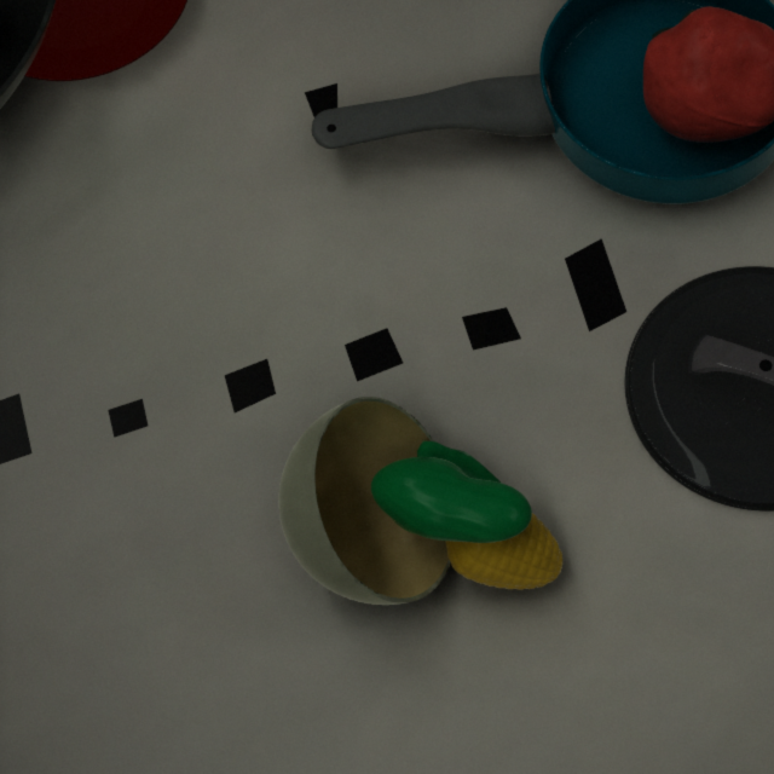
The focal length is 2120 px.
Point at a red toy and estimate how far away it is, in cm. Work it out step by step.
Pixel: (711, 75)
Endpoints: (717, 7), (717, 141)
Size in the image = 141 - 7 = 134 px
Actual size ≈ 5.6 cm
Depth = focal length × actual size / size in the image = 2120 × 5.6 / 134 = 88.6 cm
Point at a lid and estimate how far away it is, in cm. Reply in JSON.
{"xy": [734, 393], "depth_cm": 86.2}
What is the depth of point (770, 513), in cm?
85.1
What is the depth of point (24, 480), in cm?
84.5
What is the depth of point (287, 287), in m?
0.890
